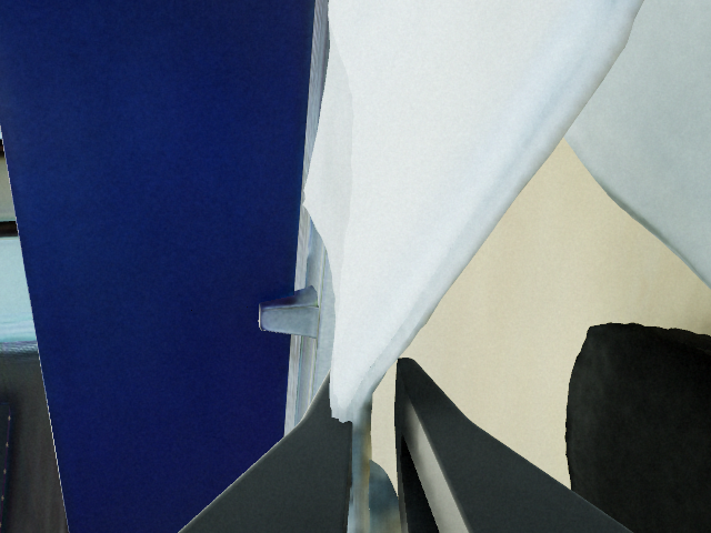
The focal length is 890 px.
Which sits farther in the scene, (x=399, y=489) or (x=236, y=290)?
(x=236, y=290)

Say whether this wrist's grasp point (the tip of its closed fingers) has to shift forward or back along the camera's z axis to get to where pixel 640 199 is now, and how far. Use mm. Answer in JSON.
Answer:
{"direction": "forward", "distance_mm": 140}

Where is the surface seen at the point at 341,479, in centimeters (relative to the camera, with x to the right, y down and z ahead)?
(-0.2, 2.6, 10.9)

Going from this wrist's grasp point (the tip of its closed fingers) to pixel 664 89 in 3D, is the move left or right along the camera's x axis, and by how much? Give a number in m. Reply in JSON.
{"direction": "right", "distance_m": 0.095}

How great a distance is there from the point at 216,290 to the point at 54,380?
22.9 cm

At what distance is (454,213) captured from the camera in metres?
0.116

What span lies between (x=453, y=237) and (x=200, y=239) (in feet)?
2.956

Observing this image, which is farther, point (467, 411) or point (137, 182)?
point (137, 182)

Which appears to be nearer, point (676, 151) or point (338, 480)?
point (338, 480)

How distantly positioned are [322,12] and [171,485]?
676 millimetres

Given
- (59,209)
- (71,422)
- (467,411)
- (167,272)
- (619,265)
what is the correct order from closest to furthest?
1. (619,265)
2. (467,411)
3. (59,209)
4. (167,272)
5. (71,422)

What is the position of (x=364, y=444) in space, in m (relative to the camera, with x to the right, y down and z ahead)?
(0.001, 0.027, 0.134)

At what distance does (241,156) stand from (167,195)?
91mm

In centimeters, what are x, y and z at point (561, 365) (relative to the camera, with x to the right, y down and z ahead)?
(13.3, 6.4, 57.8)

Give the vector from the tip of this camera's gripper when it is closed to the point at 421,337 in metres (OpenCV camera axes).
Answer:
(0.062, 0.047, 0.713)

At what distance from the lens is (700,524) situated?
1.141ft

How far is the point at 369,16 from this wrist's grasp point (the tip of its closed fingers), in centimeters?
9.3

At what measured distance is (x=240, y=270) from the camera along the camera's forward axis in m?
1.040

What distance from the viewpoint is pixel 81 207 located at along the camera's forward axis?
0.931 m

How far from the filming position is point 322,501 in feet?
0.339

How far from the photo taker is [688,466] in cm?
35.3

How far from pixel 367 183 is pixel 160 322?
0.928 m

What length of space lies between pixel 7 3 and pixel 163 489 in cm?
71.8

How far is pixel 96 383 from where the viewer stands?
109.2 cm

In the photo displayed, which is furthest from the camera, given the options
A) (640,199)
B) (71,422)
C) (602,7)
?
(71,422)

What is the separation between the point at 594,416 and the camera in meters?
0.419

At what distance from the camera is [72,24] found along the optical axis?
0.809 metres
